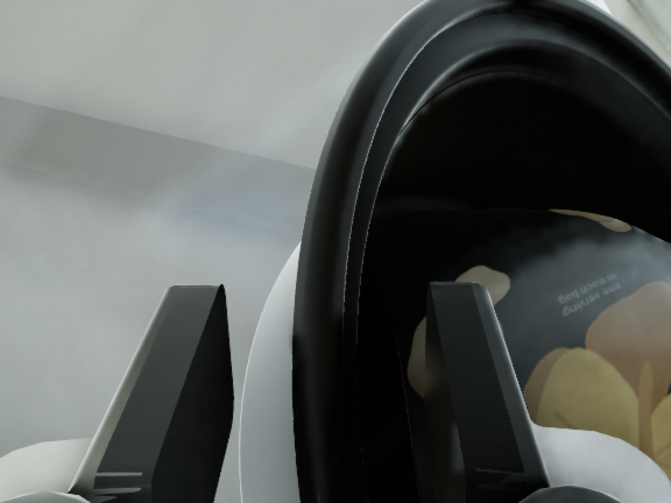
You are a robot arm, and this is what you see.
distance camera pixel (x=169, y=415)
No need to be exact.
7 cm.
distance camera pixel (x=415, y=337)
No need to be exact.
12 cm.
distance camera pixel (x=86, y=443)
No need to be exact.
7 cm.
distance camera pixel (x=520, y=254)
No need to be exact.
14 cm.
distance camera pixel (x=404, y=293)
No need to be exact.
13 cm.
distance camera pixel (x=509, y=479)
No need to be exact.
6 cm.
